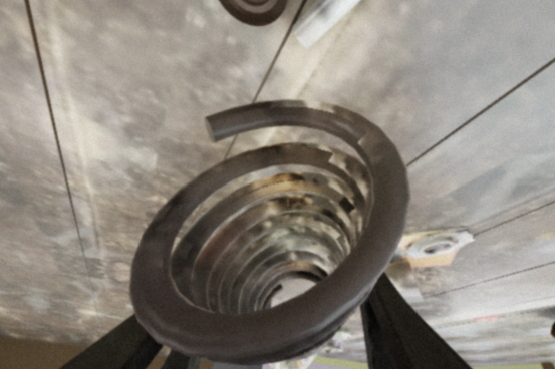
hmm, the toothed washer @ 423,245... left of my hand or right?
Right, I think.
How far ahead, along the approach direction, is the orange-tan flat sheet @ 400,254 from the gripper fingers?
Around 9.1 in to go.
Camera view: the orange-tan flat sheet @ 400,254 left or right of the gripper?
Right.
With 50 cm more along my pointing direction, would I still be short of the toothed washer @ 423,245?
no
